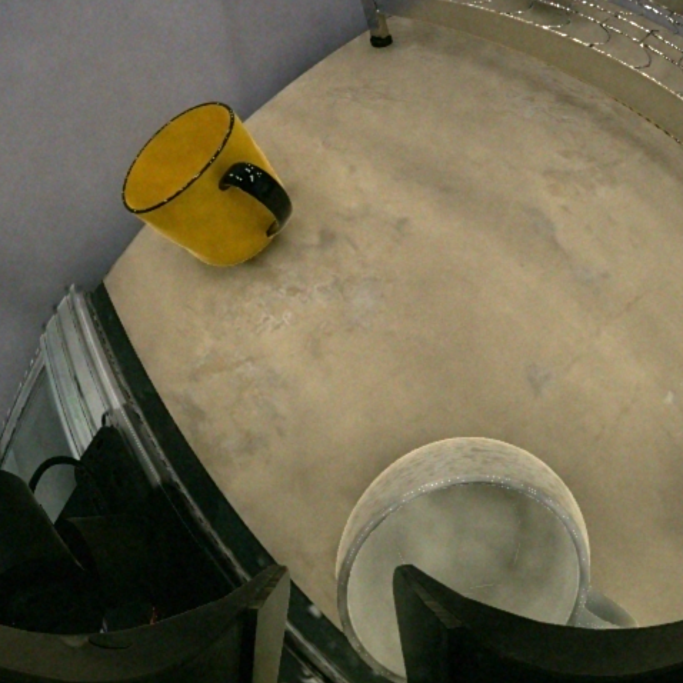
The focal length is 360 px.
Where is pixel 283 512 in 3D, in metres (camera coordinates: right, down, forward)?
(-0.034, 0.100, 0.191)

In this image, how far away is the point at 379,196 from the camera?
228 mm

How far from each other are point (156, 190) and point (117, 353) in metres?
0.155

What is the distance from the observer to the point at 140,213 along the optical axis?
0.173 meters

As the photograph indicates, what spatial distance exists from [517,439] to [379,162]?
0.204m

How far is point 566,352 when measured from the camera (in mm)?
167

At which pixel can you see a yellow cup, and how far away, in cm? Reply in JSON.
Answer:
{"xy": [216, 213], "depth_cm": 18.9}

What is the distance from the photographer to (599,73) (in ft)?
0.453

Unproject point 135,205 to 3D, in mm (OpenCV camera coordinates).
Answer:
(-133, -88, 193)

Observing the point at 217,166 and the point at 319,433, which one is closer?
the point at 217,166

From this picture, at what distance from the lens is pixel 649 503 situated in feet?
0.422

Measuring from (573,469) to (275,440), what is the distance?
6.65 inches

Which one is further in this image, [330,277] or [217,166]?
[330,277]

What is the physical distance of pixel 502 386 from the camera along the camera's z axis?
17.4 cm

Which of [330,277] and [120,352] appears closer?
[330,277]

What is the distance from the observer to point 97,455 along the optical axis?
22.6 centimetres

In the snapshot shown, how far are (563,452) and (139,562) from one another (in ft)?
0.812

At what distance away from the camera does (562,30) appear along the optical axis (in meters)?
0.226
